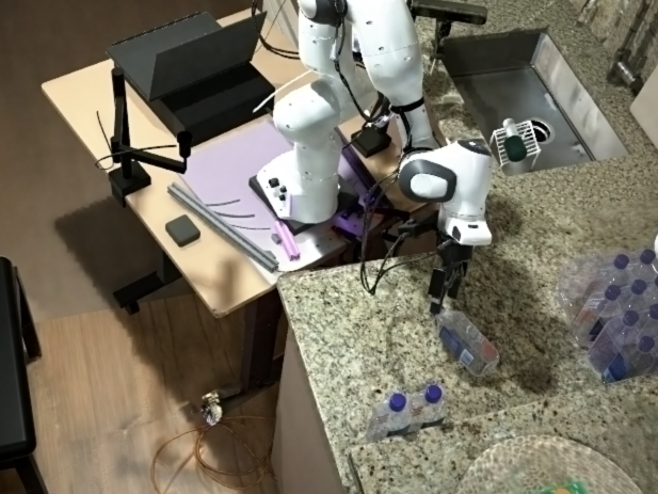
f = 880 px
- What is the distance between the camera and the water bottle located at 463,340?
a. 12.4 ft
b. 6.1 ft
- b.
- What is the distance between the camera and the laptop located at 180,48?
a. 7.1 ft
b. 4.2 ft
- a.
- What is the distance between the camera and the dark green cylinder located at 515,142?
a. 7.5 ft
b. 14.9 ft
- a.
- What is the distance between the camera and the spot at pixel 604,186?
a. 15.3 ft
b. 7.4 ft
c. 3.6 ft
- b.
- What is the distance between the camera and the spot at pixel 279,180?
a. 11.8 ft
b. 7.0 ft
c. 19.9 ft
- b.
